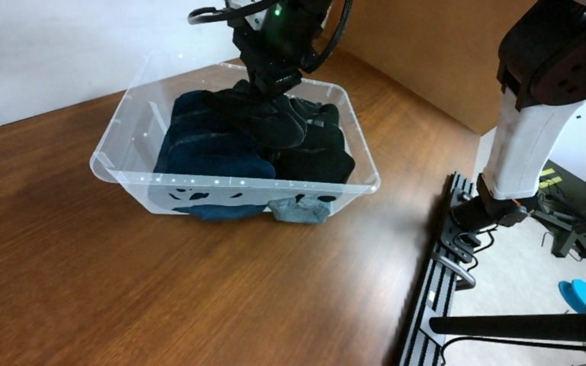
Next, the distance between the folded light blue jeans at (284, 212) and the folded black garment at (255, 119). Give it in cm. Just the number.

17.2

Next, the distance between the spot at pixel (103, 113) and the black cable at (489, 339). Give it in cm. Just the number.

74.5

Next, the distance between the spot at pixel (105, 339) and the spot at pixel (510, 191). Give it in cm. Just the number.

61.5

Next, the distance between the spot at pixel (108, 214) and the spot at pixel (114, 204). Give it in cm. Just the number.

1.8

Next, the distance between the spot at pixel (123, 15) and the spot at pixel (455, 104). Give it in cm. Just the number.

104.6

